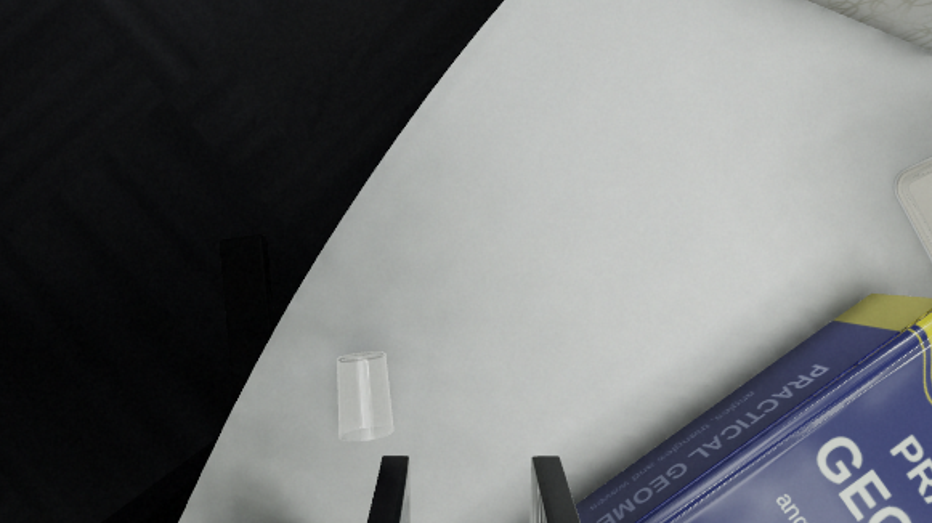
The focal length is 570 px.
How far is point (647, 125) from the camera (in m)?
0.287
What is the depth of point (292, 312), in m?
0.274
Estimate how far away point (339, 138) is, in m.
1.015
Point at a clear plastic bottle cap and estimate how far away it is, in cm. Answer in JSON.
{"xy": [356, 390], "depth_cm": 24.7}
